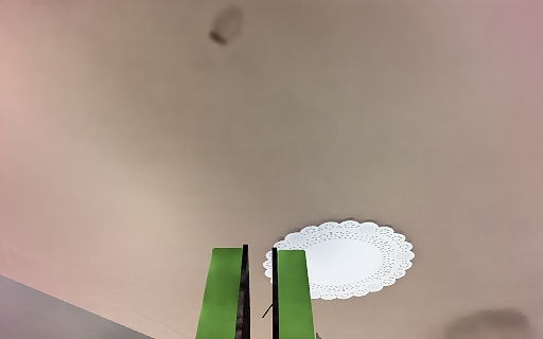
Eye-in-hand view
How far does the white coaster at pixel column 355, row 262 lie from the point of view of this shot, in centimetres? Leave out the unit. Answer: 28.9
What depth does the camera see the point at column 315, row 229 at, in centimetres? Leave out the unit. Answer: 25.9
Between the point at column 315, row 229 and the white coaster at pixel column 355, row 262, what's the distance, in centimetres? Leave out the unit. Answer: 4.9
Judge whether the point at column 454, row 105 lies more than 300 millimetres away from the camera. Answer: no
